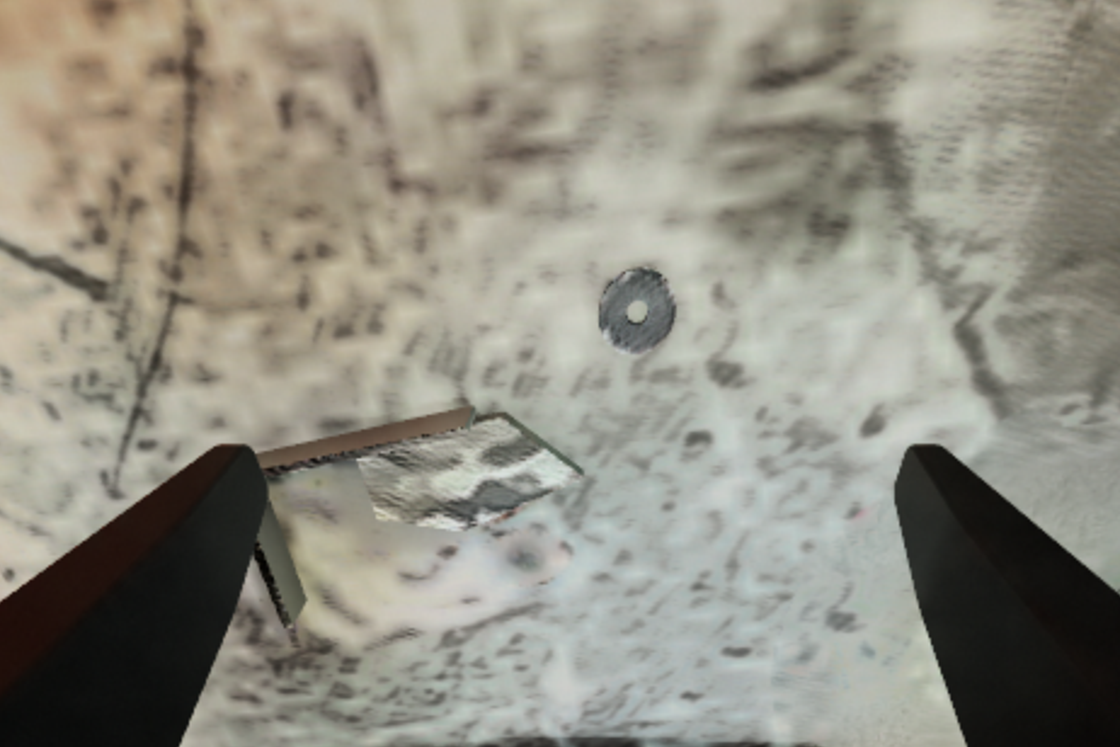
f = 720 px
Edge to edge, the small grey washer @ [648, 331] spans 2.0 centimetres.
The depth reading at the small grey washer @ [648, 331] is 18.7 centimetres.
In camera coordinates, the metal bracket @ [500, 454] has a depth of 19.9 centimetres.
